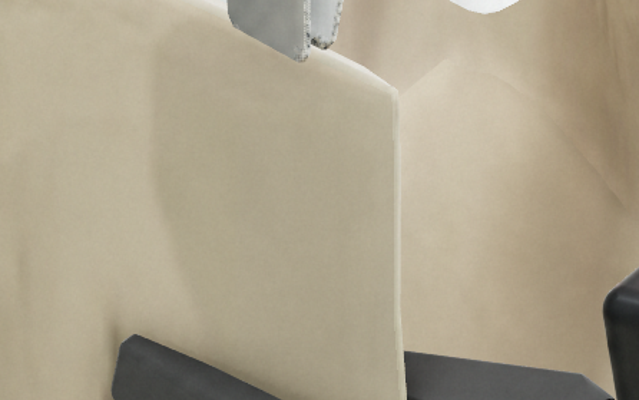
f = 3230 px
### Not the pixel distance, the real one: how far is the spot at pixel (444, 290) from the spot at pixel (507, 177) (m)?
around 0.051 m

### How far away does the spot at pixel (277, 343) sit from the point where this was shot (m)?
around 0.521 m

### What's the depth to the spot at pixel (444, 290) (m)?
around 1.053 m

